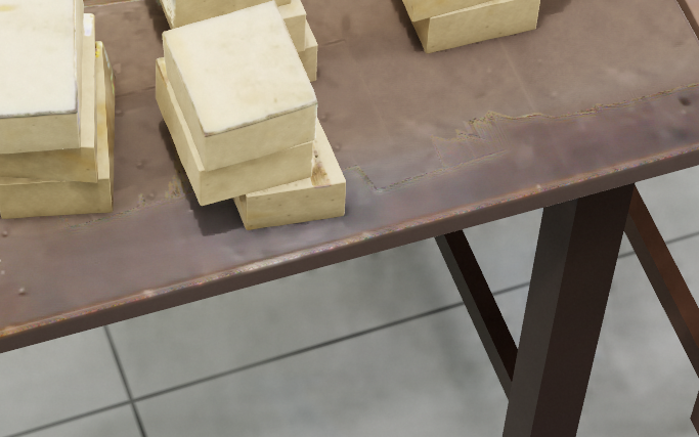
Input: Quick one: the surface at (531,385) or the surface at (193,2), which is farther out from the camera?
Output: the surface at (531,385)
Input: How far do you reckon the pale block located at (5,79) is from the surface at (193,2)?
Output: 0.5 ft
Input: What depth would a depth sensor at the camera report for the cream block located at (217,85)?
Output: 6.0 ft
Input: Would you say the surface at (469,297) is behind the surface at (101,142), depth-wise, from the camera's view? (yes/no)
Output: yes
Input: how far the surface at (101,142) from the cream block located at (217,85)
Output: 0.4 ft
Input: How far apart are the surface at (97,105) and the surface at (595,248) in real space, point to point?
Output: 1.7 ft
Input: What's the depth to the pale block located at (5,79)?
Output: 5.9 ft
